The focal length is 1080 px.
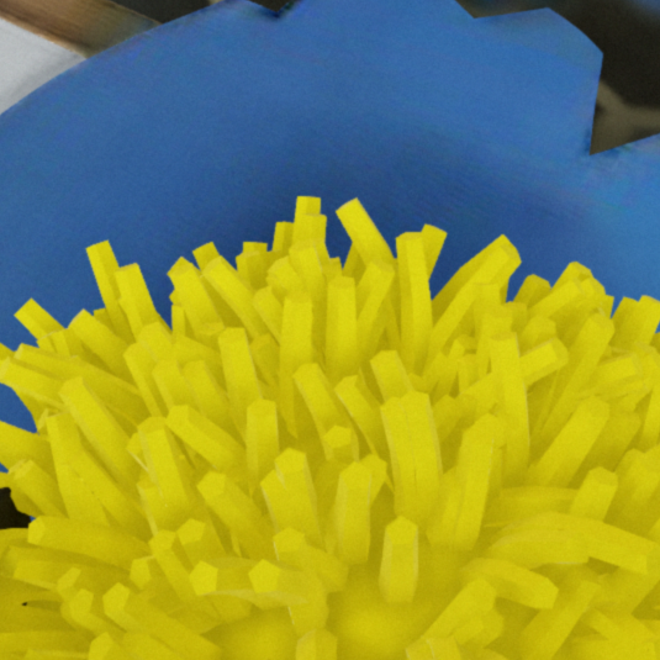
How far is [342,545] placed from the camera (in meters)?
0.098

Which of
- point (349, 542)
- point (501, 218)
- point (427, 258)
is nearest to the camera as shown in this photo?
point (349, 542)

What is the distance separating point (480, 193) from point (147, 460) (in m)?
0.116

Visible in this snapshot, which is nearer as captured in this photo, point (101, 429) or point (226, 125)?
point (101, 429)

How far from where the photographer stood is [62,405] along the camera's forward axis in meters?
0.108

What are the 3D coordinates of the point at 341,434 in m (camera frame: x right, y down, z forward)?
(0.001, 0.010, 0.099)

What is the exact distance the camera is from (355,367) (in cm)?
10.8

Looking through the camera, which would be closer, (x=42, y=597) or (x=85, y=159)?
(x=42, y=597)

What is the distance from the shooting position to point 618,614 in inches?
3.80

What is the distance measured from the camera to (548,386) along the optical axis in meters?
0.106

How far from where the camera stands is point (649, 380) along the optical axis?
0.339ft

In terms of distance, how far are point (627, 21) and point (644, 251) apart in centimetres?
17.4

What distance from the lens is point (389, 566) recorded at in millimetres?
93

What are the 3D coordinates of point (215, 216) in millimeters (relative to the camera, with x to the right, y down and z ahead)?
(-21, -21, 198)

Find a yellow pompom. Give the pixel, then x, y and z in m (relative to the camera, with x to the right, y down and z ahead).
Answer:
[513,595], at (0.016, 0.023, 0.093)

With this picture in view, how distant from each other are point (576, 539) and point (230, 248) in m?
0.116

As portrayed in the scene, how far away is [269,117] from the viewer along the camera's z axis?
0.208 meters
